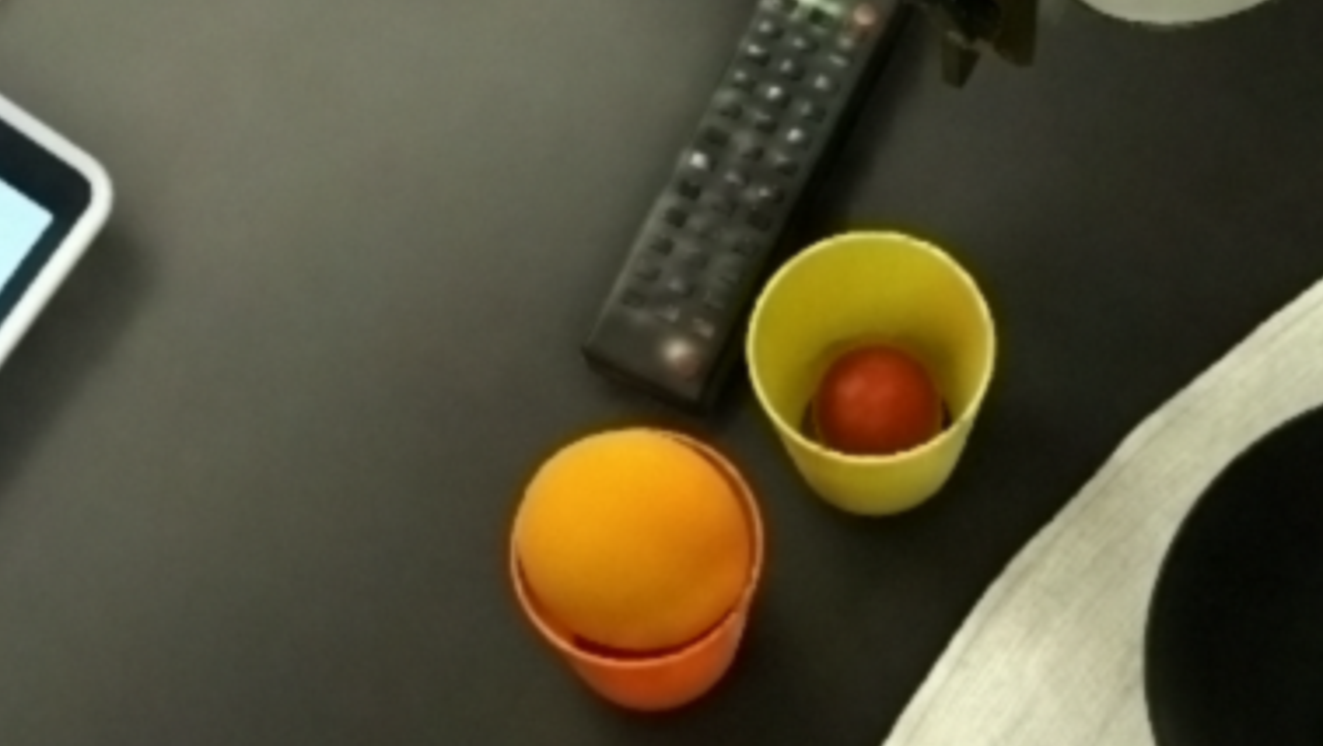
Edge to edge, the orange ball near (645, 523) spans 0.07 m.
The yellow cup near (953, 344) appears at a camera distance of 1.67 m.
